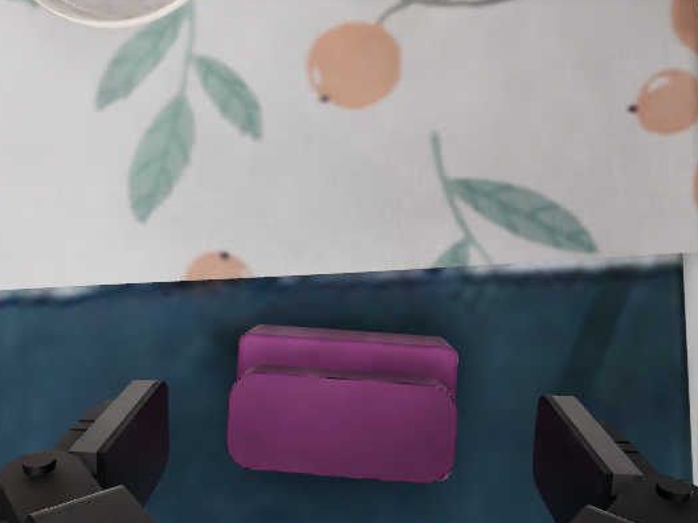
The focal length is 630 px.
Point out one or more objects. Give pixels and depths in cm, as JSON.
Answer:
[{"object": "purple toy brick", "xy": [307, 428], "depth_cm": 16.0}]

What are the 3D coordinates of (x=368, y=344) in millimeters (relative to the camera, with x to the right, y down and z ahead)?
(5, 23, 172)

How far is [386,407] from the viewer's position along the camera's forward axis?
0.525 ft

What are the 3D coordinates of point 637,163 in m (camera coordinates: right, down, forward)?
(0.087, -0.030, 0.194)

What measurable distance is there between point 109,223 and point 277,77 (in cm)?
7.0

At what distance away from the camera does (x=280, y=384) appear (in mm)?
160

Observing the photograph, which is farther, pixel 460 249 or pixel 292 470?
pixel 460 249

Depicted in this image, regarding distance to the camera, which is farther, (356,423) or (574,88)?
(574,88)

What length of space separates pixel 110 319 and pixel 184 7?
101mm

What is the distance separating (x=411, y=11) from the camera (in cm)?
19.5

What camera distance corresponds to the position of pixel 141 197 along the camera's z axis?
7.72 inches

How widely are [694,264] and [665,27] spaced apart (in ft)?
0.240

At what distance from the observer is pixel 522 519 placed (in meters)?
0.195

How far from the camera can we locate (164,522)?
0.646ft

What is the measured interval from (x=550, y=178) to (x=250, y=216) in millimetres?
93

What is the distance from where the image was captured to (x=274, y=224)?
19.5 centimetres

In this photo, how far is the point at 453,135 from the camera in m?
0.195
